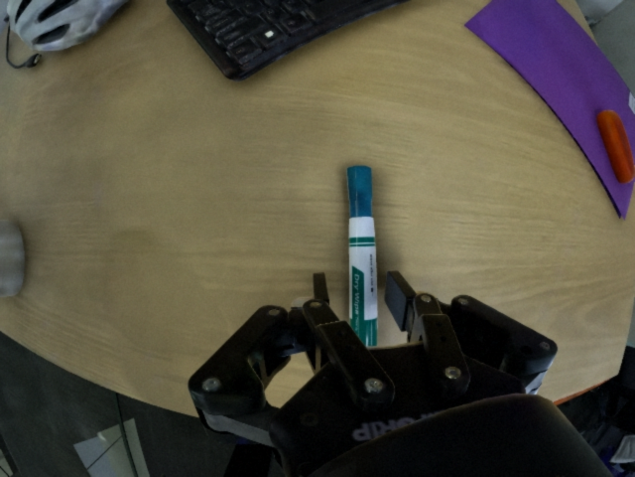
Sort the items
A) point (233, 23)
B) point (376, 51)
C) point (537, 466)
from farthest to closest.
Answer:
point (376, 51)
point (233, 23)
point (537, 466)

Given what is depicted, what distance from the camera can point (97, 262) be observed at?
18.5 cm

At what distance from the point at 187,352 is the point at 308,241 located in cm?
12.5

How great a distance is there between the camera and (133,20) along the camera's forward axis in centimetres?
19.3

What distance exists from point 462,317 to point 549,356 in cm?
4.8

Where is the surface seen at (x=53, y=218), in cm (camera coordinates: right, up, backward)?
(-25.7, 2.0, -18.6)

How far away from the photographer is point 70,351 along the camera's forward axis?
0.182 m

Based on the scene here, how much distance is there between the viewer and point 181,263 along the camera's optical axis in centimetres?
18.7

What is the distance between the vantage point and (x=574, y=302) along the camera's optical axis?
0.622ft

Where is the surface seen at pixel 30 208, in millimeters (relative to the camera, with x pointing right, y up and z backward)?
(-308, 32, -185)

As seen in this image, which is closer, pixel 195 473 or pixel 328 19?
pixel 328 19

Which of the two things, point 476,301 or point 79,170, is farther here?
point 79,170

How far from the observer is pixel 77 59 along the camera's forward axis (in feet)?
0.627

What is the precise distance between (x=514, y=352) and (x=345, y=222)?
0.435ft

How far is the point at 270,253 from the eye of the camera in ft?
0.615

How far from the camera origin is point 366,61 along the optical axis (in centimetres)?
19.3

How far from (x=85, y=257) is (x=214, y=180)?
14.1 cm
